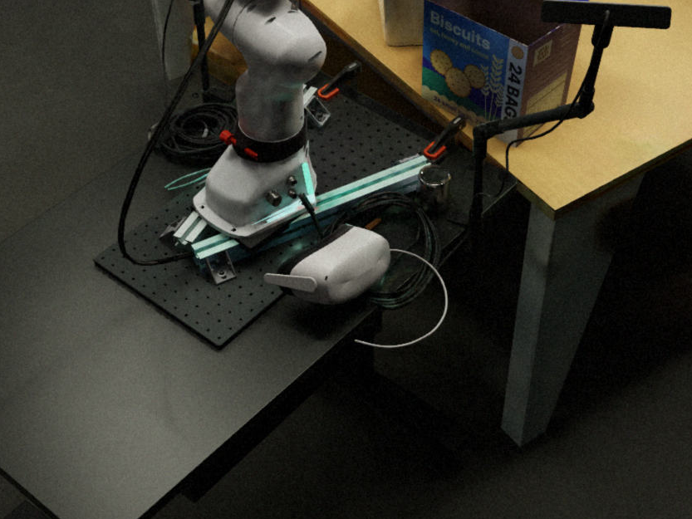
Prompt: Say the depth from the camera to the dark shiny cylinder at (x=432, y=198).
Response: ~217 centimeters

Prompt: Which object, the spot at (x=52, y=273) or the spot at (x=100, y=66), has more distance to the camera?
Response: the spot at (x=100, y=66)

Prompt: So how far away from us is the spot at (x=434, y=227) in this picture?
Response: ~216 centimeters

